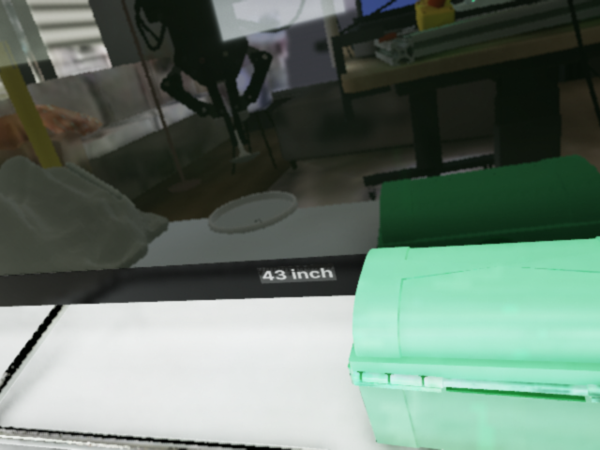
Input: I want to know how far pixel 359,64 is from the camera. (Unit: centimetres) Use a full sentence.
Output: The distance from the camera to pixel 359,64 comes out to 22.5 cm.
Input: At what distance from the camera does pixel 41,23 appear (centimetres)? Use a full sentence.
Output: The range from the camera to pixel 41,23 is 25.9 cm.
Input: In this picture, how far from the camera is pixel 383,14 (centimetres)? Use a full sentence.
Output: The camera sees pixel 383,14 at a depth of 21.2 cm.
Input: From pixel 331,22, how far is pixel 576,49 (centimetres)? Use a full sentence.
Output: The 3D distance between pixel 331,22 and pixel 576,49 comes to 11.3 cm.
